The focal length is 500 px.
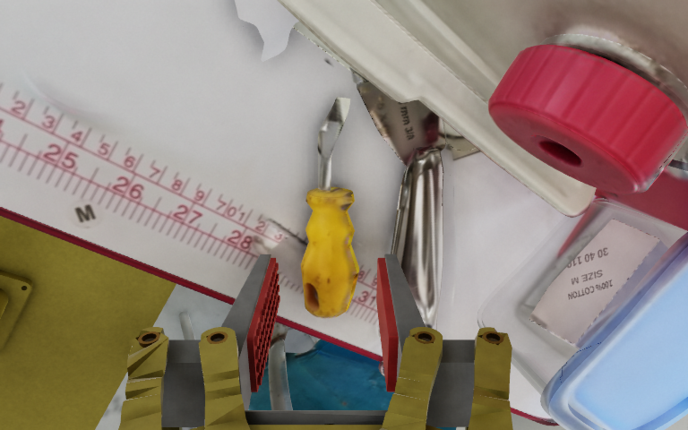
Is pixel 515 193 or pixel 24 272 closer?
pixel 515 193

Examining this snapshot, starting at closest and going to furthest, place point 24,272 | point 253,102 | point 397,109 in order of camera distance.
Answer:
point 253,102
point 397,109
point 24,272

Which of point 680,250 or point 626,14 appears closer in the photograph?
point 626,14

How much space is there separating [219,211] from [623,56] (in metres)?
0.16

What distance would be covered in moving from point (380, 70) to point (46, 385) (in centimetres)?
74.5

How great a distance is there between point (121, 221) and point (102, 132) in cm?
3.6

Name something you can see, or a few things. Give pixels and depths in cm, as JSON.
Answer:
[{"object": "yellow stubby screwdriver", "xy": [323, 266], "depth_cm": 21.7}, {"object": "red dial", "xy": [593, 145], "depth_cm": 10.8}]

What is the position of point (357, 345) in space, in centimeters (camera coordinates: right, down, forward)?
(0.7, 7.0, 26.8)

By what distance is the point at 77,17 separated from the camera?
0.17 meters

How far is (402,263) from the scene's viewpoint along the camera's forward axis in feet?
0.79

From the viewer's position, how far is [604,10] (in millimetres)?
107

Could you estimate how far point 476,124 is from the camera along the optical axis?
160mm

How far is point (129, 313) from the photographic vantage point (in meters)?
0.70

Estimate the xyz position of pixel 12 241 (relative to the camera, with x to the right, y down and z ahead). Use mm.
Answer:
(-404, 32, 612)

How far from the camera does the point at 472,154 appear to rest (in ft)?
0.82

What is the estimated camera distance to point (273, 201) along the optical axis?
0.727ft

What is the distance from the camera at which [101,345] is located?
2.294ft
